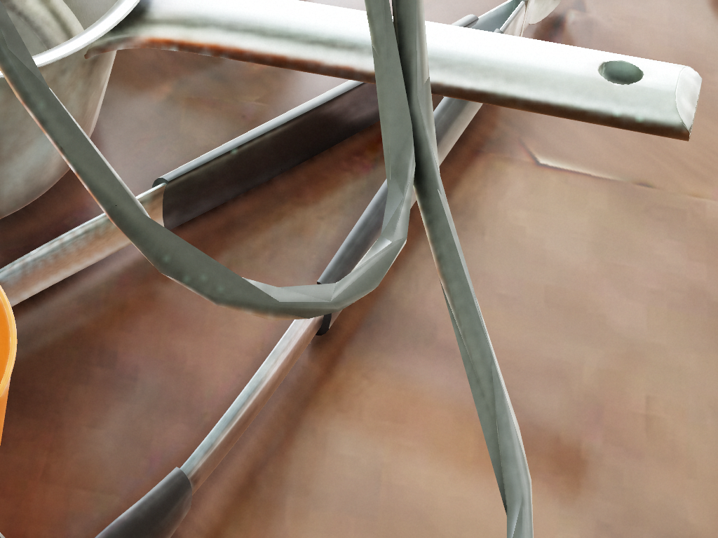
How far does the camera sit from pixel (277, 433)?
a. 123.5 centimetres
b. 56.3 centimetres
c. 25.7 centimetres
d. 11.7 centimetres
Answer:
b
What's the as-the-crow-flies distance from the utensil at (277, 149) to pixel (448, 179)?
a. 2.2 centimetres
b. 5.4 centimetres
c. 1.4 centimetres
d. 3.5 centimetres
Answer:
b
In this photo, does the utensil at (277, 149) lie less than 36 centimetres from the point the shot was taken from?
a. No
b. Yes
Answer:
a
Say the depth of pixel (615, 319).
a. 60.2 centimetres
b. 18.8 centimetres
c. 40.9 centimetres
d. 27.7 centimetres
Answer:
a
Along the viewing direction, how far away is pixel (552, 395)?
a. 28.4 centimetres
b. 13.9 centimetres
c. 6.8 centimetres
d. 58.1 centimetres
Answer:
d
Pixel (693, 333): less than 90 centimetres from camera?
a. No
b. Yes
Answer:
b
